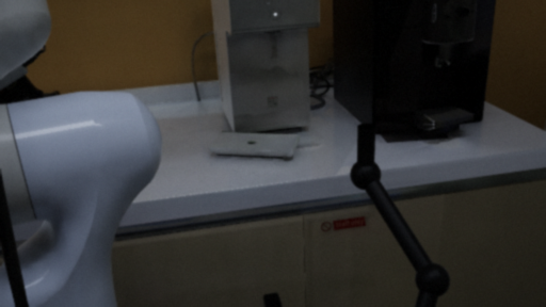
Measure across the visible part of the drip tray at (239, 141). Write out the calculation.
Real size ≈ 18.6 cm
Edge pixels: (211, 143), (296, 146)
Size in pixels = √((296 − 211)² + (146 − 143)²) = 85 px
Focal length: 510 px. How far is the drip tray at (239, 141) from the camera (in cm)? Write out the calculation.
Distance from the camera = focal length × real size / size in pixels = 510 × 18.6 / 85 = 111.6 cm
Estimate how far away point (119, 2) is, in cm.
138.0
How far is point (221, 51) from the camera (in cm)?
121.0
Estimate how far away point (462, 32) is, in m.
1.082
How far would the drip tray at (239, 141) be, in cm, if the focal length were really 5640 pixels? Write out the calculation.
Distance from the camera = focal length × real size / size in pixels = 5640 × 18.6 / 85 = 1234.2 cm
